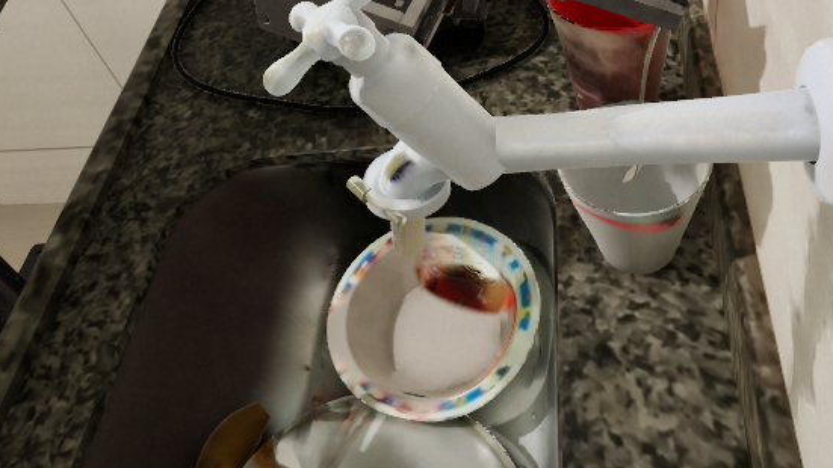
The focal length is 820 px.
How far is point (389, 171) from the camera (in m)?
0.297
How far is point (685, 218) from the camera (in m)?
0.476
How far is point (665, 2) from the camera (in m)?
0.387
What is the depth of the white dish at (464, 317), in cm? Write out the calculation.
Physical size ≈ 16.5 cm
Opposite edges: (386, 413), (481, 223)
Size in pixels = √((481 - 386)² + (413 - 223)²) = 212 px
Depth = focal length × physical size / size in pixels = 820 × 16.5 / 212 = 63.8 cm
